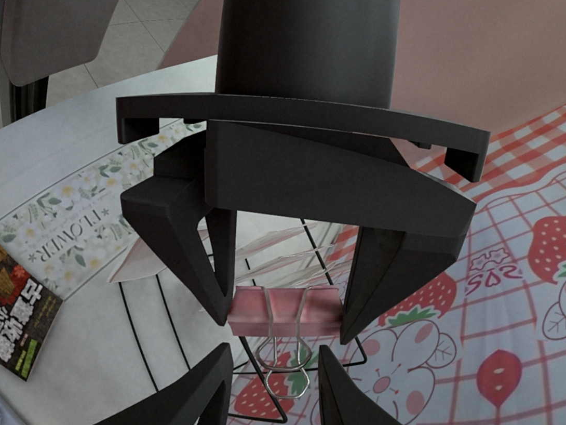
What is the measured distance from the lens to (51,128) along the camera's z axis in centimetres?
37.6

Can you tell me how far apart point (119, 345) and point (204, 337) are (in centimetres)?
14.8

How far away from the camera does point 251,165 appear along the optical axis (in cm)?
6.5

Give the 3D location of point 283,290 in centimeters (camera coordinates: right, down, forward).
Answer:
(0.0, 4.1, 14.8)

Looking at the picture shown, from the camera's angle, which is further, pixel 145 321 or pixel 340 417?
pixel 145 321

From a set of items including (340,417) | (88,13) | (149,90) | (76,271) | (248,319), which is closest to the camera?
(340,417)

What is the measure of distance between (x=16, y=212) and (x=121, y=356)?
0.269 m

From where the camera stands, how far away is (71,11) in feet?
0.764

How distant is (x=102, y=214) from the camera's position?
40.6cm

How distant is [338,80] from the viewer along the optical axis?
60 millimetres

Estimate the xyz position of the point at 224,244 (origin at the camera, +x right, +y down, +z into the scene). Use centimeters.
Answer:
(-2.7, 1.5, 12.8)

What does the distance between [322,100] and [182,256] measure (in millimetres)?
62

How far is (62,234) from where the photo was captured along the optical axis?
347 mm

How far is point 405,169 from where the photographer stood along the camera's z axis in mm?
64

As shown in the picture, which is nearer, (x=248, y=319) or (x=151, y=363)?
(x=248, y=319)

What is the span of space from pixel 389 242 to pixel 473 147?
0.035m

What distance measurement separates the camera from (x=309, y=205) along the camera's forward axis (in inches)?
2.64
